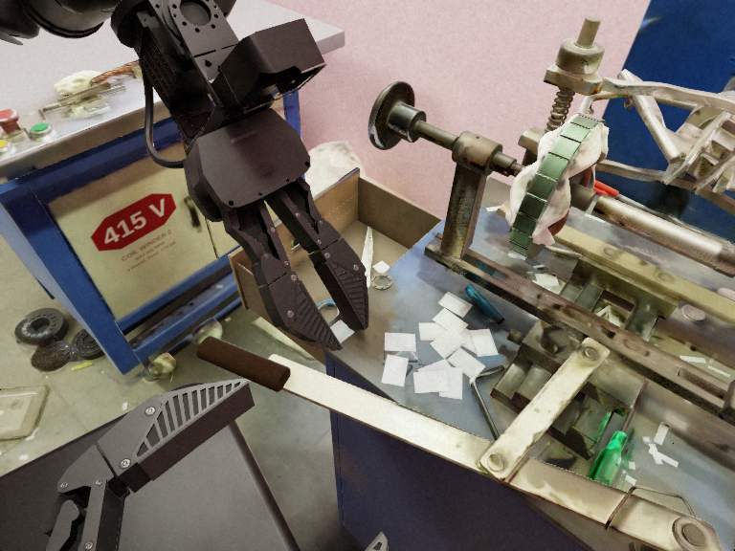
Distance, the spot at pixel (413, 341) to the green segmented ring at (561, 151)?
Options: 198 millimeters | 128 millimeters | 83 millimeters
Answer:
198 millimeters
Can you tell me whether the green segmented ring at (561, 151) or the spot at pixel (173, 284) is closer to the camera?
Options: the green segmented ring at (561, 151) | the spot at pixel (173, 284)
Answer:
the green segmented ring at (561, 151)
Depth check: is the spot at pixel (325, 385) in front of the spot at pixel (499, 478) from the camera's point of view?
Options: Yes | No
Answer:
No
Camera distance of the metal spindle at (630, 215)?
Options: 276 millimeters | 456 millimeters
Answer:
276 millimeters
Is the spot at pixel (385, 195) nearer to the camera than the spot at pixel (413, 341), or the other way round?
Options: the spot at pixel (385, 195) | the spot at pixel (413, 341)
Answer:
the spot at pixel (413, 341)
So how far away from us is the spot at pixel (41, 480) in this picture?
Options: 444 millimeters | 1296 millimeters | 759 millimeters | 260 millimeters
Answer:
759 millimeters
